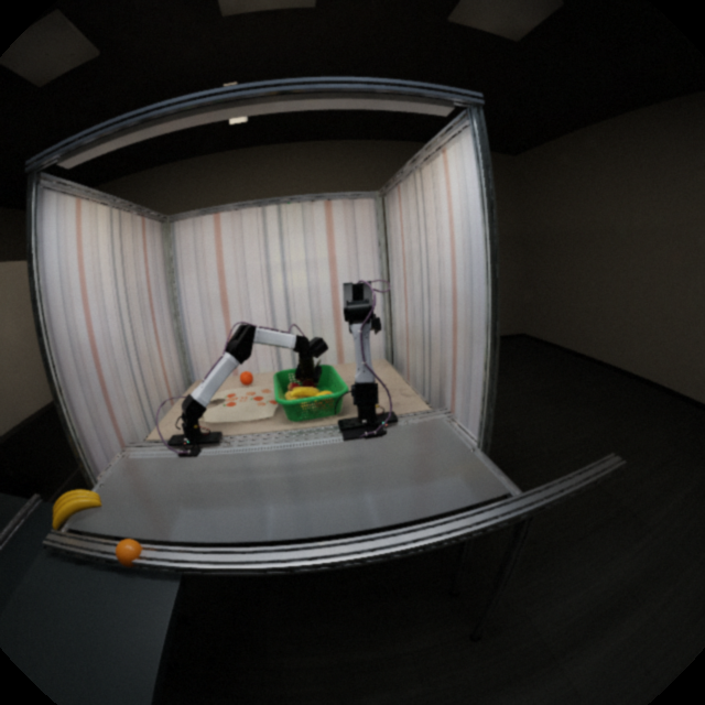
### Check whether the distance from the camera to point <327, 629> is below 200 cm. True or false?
True

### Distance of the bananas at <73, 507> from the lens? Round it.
I'd say 53 cm.

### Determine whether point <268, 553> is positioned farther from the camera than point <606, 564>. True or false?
False

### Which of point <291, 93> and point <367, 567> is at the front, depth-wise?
Should be point <291, 93>.

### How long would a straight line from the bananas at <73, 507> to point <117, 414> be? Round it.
47 cm

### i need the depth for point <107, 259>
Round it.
Its depth is about 93 cm.

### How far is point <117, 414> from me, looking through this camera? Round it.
Looks like 94 cm.

